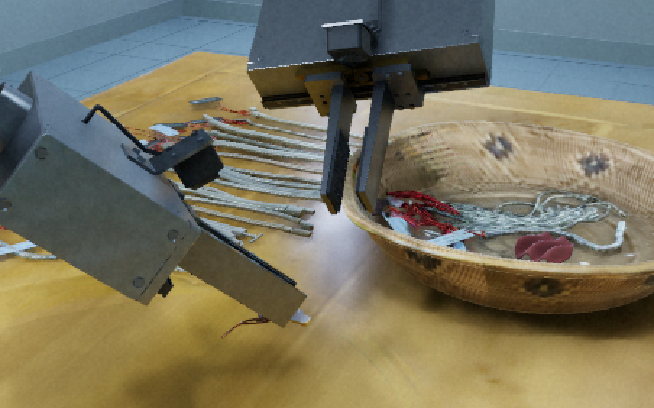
> Find which of the spot at pixel <511, 294> and the spot at pixel <569, 236> lies farther from the camera.
The spot at pixel <569, 236>.
> Say whether the dark pinkish-red cloth at pixel <557, 253> is located less than 900 millimetres from the camera that shot this.
Yes.
> Estimate how far the silver chain bracelet at pixel <619, 235> lies from the dark pinkish-red cloth at pixel <557, 253> in the physical scene. Measure in millimetres.
62 millimetres.
> Calculate the distance from the spot at pixel <217, 60> to the spot at pixel <174, 376>. Measure in millimetres.
755 millimetres.
